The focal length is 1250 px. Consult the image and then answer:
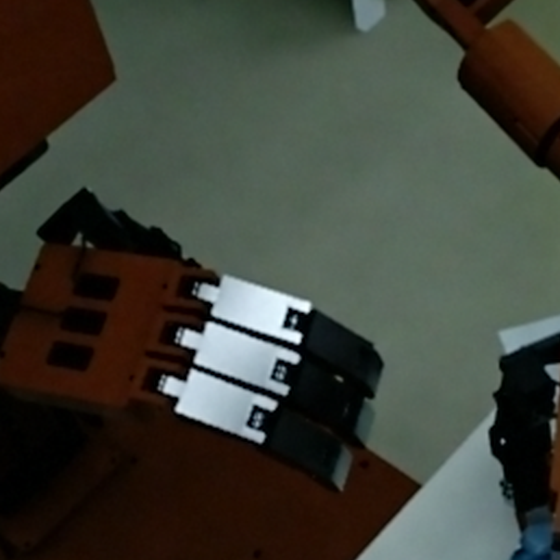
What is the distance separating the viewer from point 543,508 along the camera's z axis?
0.940 m

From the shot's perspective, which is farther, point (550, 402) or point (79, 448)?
point (79, 448)

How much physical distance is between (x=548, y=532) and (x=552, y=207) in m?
1.329

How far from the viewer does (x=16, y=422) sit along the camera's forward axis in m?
1.488

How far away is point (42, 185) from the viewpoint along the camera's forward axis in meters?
2.401

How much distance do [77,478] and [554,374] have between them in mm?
732

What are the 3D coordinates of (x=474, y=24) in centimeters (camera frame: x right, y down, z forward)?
(16.7, -21.6, 109.4)

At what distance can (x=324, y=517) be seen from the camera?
1.519 metres

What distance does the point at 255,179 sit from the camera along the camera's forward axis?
7.641 ft

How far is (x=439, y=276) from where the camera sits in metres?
2.125

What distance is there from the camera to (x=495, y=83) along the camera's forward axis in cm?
106.2

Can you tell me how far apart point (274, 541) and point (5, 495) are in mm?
327

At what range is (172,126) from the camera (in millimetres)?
2444

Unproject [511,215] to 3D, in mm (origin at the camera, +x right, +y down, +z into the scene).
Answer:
(402, -111, 2182)

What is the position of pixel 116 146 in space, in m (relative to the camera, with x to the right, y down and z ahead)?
(-0.303, -0.245, 2.435)

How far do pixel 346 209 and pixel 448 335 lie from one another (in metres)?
0.333

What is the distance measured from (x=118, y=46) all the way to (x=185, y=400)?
1.831 metres

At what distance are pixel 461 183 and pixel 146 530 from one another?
977mm

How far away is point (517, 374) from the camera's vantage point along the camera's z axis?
86.9cm
